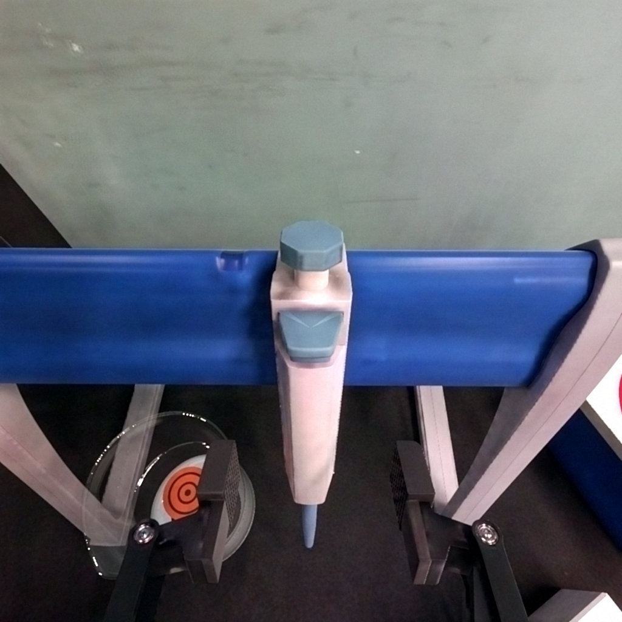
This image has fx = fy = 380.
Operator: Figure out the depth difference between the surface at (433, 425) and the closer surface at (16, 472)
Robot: 127 millimeters.
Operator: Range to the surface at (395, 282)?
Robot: 137 millimeters.
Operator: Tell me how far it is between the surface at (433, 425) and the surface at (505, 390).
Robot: 169 millimeters.
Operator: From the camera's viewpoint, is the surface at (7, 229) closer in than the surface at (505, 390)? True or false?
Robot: False.
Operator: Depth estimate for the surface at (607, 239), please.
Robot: 132 millimeters.
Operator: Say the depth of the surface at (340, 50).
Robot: 430 millimeters.
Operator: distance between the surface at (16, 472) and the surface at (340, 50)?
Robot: 485 millimeters.
